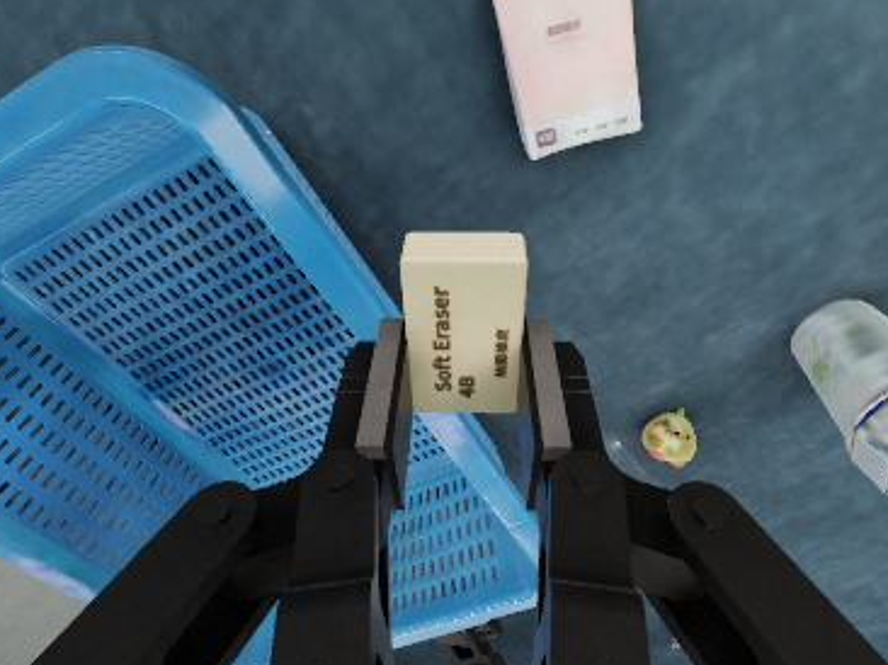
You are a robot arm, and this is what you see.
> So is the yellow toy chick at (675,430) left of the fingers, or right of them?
Right
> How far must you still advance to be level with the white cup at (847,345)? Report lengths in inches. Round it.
Approx. 5 in
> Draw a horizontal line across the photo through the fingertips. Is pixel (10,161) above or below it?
Above
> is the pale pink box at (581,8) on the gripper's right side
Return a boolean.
True
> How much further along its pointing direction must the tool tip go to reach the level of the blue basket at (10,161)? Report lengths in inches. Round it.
Approx. 3 in
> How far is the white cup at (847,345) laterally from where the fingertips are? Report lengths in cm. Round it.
Right 21 cm
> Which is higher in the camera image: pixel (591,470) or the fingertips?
The fingertips
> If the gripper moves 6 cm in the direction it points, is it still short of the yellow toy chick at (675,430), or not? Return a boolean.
True
